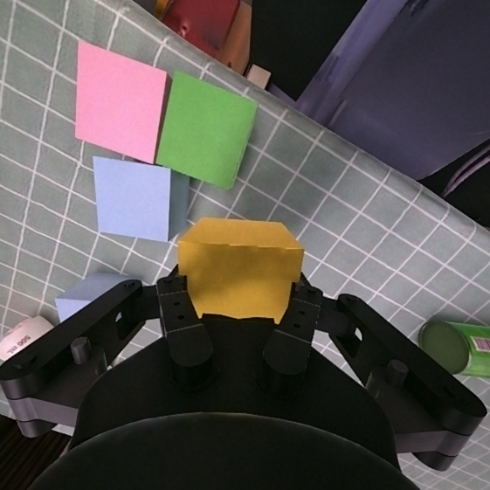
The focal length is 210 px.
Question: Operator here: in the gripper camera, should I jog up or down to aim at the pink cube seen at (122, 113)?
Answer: up

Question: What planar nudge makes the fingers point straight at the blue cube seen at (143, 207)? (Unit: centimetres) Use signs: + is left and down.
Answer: +9.2, -4.0

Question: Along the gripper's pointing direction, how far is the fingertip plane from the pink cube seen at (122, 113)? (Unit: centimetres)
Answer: 5.5

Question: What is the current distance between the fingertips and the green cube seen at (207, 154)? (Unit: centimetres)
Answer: 10.6

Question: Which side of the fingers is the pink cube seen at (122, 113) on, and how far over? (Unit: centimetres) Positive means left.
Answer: +9.8

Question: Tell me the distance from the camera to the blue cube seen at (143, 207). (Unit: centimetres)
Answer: 19.4

